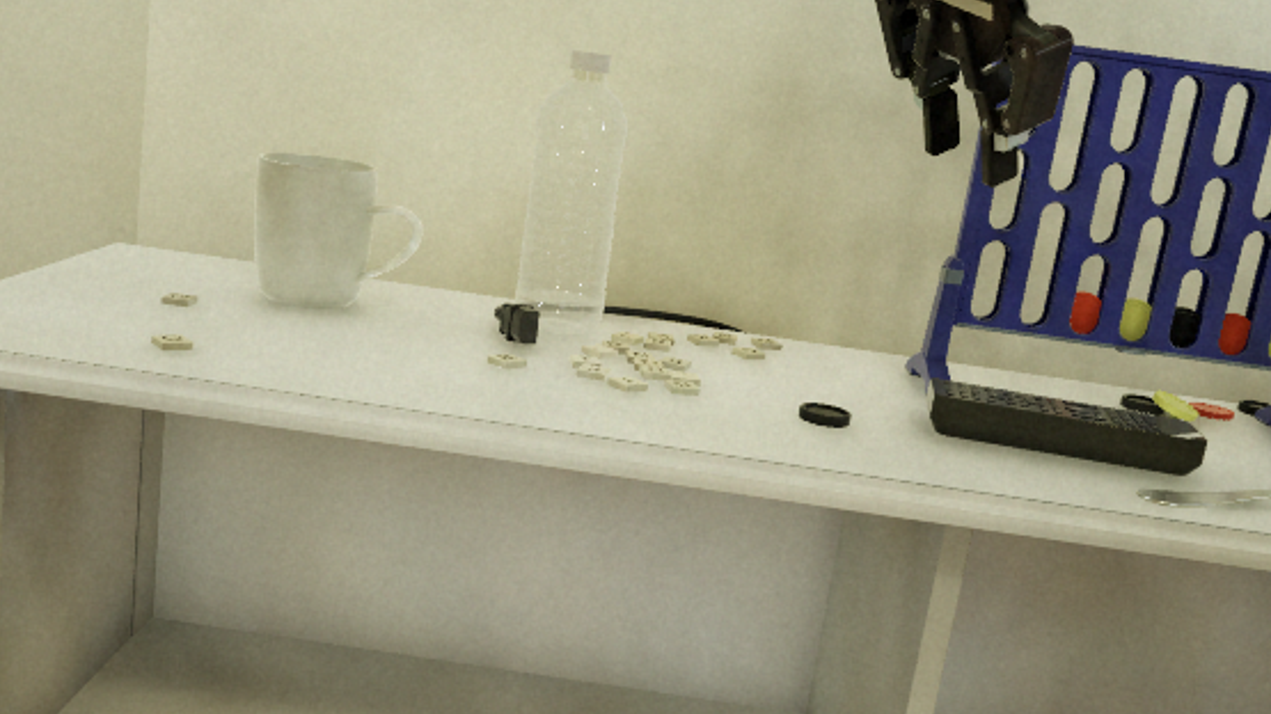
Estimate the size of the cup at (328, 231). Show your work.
Actual size ≈ 11.5 cm
Endpoints: (254, 231), (423, 231)
Size in pixels = 423 − 254 = 169 px
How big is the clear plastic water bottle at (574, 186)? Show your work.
Actual size ≈ 18.4 cm
Endpoints: (557, 334), (588, 71)
Size in pixels = √((588 − 557)² + (334 − 71)²) = 265 px
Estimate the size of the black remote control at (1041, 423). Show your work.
Actual size ≈ 16.2 cm
Endpoints: (925, 404), (1204, 451)
Size in pixels = √((1204 − 925)² + (451 − 404)²) = 283 px
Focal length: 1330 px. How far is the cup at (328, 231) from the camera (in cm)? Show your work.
Distance from the camera = focal length × actual size ÷ size in pixels = 1330 × 11.5 ÷ 169 = 90.5 cm
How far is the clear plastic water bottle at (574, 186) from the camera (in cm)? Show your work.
Distance from the camera = focal length × actual size ÷ size in pixels = 1330 × 18.4 ÷ 265 = 92.3 cm
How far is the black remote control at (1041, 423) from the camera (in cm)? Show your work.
Distance from the camera = focal length × actual size ÷ size in pixels = 1330 × 16.2 ÷ 283 = 76.1 cm
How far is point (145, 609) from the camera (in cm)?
110.2
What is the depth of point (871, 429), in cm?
81.1
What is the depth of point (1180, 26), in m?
1.037
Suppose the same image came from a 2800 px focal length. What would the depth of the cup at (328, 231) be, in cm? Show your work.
Distance from the camera = focal length × actual size ÷ size in pixels = 2800 × 11.5 ÷ 169 = 190.5 cm
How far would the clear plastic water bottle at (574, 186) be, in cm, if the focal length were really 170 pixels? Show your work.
Distance from the camera = focal length × actual size ÷ size in pixels = 170 × 18.4 ÷ 265 = 11.8 cm
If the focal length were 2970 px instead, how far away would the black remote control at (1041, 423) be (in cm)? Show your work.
Distance from the camera = focal length × actual size ÷ size in pixels = 2970 × 16.2 ÷ 283 = 170.0 cm
